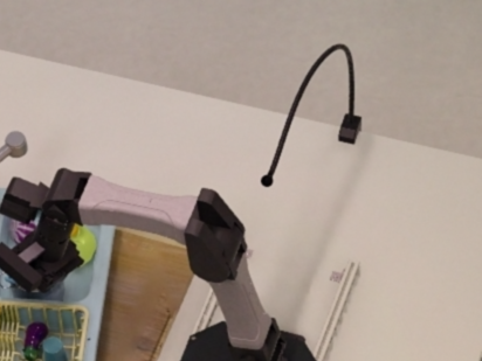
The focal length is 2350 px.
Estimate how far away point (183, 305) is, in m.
4.055
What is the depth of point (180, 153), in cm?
423.8
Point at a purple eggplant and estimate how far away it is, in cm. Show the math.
Location: (31, 353)
Endpoints: (24, 356), (41, 322)
Span in the image = √((41 − 24)² + (356 − 322)²) = 38 px
Physical span ≈ 6.7 cm
Depth = focal length × physical span ÷ span in the image = 2350 × 6.7 ÷ 38 = 414.3 cm
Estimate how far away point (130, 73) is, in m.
5.299
